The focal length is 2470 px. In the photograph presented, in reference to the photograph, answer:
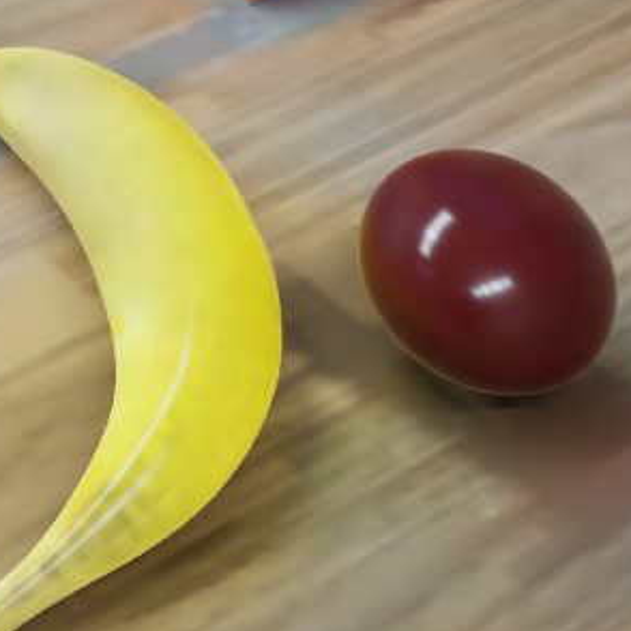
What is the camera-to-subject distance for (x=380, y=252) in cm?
46.2

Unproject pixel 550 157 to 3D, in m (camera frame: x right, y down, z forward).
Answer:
(0.051, -0.034, 0.540)

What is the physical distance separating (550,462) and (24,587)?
0.10 meters

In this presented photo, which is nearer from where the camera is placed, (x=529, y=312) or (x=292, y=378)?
(x=529, y=312)

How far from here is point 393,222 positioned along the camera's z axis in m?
0.46

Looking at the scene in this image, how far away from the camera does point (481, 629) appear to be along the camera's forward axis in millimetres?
433

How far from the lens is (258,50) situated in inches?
22.66

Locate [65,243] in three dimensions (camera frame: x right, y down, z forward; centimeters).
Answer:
(-5.3, -1.5, 52.2)

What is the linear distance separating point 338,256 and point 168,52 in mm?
87

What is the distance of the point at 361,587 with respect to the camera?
442 mm

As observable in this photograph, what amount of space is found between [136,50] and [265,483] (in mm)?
151

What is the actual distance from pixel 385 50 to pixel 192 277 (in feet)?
0.43

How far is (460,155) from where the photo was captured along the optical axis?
47.3 centimetres

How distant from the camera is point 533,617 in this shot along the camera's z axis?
0.44 metres

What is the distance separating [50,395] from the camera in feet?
1.59
